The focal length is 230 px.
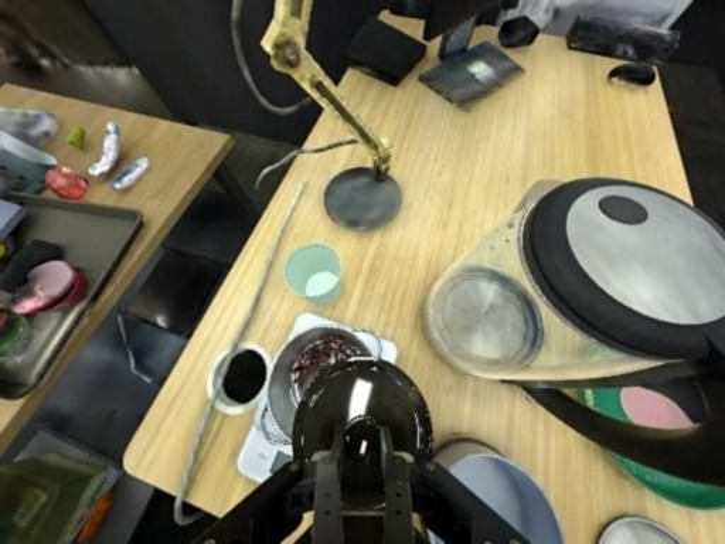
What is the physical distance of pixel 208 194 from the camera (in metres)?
1.236

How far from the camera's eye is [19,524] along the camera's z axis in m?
0.640

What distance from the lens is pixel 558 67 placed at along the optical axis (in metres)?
0.595

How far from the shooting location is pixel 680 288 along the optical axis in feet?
0.388

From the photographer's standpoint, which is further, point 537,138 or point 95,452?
point 95,452

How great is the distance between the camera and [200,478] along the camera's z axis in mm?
279

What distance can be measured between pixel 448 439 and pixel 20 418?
0.703m

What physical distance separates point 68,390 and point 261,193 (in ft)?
4.061

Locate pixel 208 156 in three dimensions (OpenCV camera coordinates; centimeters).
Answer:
(-40.8, -30.6, 60.6)

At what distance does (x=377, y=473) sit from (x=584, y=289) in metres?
0.193

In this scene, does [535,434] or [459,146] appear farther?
[459,146]

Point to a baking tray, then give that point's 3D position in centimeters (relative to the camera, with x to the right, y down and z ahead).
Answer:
(99,235), at (-59.0, -8.1, 51.3)

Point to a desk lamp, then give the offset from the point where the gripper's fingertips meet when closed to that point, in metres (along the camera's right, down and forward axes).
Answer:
[380, 196], offset (0.033, -0.271, 0.244)

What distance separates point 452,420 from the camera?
0.983 feet

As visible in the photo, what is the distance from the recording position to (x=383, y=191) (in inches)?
16.76

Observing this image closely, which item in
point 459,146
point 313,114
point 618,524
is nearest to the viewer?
point 618,524

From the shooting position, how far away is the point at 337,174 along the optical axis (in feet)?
1.455

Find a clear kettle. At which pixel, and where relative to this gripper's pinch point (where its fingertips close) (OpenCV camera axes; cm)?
(656, 275), offset (15.5, -12.9, -5.8)

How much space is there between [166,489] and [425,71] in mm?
935

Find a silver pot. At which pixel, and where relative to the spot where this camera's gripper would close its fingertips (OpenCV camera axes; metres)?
[279, 394], offset (-0.096, 0.011, 0.086)

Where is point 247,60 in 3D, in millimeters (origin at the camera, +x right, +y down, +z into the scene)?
(-553, -1015, 1095)
